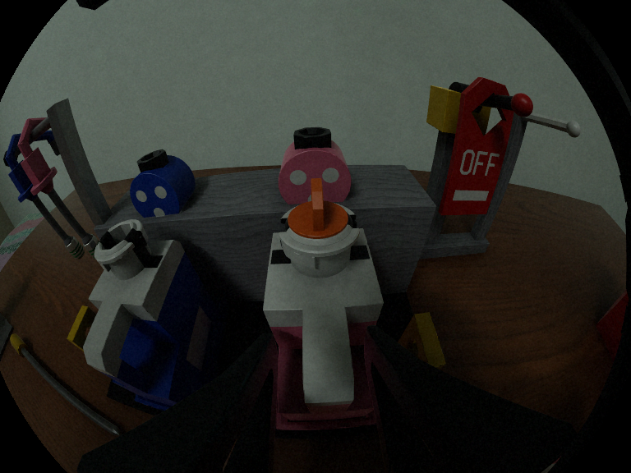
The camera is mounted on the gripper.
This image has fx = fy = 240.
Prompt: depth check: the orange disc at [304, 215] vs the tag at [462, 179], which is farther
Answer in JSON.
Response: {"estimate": "tag"}

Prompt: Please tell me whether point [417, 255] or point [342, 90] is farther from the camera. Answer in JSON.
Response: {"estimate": "point [342, 90]"}

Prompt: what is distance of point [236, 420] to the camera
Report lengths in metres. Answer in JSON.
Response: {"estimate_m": 0.04}

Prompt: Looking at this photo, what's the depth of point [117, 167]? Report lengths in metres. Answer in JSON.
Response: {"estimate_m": 0.42}

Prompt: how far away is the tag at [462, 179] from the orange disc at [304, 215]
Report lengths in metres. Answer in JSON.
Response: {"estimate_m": 0.11}

